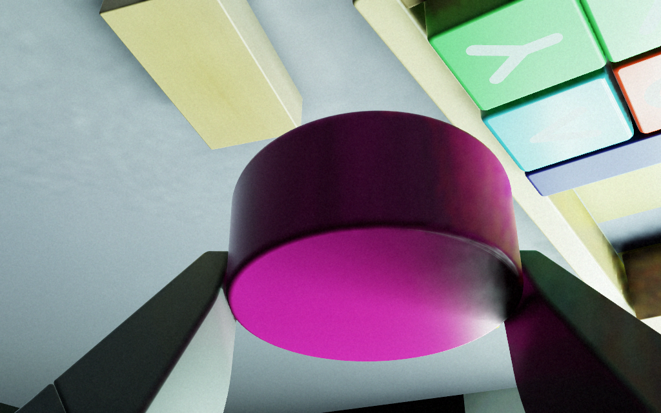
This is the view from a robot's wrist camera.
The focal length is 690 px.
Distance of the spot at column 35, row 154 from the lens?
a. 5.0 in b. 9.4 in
b
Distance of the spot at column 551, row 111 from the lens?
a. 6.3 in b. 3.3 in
a
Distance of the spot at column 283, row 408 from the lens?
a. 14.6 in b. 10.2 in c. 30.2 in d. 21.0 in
d
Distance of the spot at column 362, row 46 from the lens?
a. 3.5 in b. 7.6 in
b
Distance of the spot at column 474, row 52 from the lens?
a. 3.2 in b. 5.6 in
b
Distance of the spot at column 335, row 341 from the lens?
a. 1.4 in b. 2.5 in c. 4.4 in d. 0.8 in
c
